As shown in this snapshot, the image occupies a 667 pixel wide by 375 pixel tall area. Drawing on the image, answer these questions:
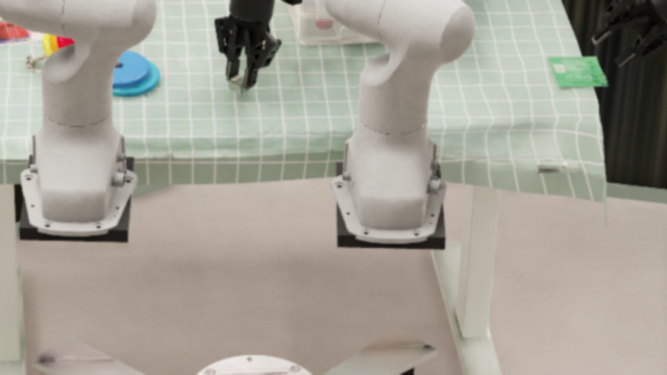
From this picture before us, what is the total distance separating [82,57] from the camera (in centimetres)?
405.7

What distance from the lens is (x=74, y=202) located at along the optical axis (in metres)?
4.129

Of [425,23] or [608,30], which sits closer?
[425,23]

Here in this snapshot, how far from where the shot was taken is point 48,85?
161.99 inches

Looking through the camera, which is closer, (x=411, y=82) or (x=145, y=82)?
(x=411, y=82)

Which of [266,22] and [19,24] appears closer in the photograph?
[19,24]

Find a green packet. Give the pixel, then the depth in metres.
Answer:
(577, 67), 4.613 metres

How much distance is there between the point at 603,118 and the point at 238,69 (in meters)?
1.174

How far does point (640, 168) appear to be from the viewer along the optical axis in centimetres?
548.5

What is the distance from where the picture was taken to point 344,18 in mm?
4087

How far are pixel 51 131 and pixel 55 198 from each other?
0.108 metres

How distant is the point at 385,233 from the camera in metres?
4.156

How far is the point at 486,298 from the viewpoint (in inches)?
199.46

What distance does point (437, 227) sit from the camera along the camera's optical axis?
418.2 cm

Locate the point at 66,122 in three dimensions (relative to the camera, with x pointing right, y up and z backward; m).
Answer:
(-0.418, 0.102, -4.133)

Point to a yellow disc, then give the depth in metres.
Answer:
(46, 42), 4.511 metres

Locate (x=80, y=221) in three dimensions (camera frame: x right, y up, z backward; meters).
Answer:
(-0.397, -0.053, -4.145)

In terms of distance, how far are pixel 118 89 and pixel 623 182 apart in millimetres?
1422

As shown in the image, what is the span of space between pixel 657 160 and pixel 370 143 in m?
1.435
